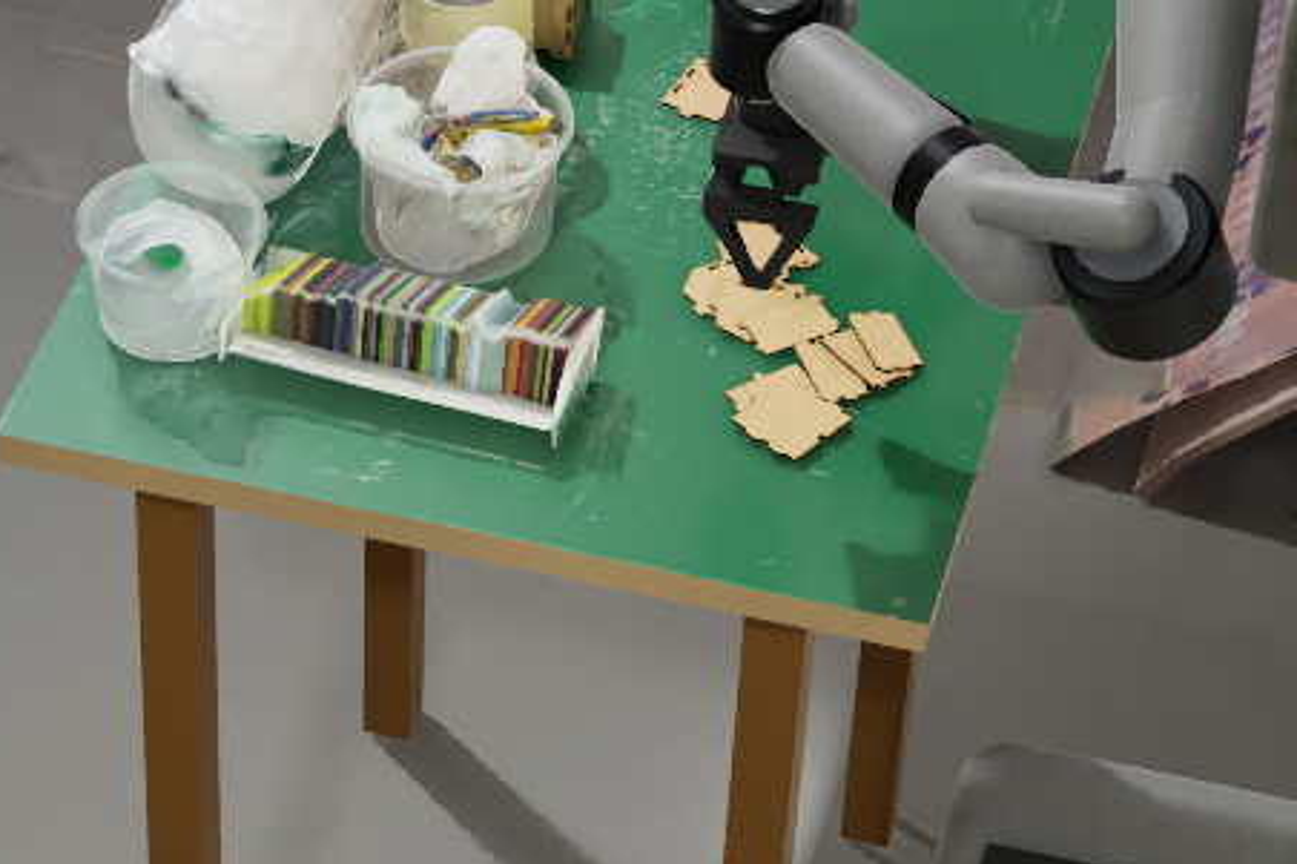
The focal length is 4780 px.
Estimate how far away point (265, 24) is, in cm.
302.9
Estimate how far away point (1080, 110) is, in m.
3.194
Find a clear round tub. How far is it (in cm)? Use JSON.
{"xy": [400, 231], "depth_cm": 303.5}
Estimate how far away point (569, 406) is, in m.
2.951
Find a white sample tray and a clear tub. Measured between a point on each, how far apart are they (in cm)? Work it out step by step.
White sample tray: pixel (560, 411), depth ≈ 293.3 cm
Clear tub: pixel (110, 202), depth ≈ 301.3 cm
Difference across the image ≈ 31.2 cm
Depth difference = 301.3 - 293.3 = 8.0 cm
Total distance = sqrt(difference across the image^2 + depth difference^2) = sqrt(31.2^2 + 8.0^2) = 32.2 cm
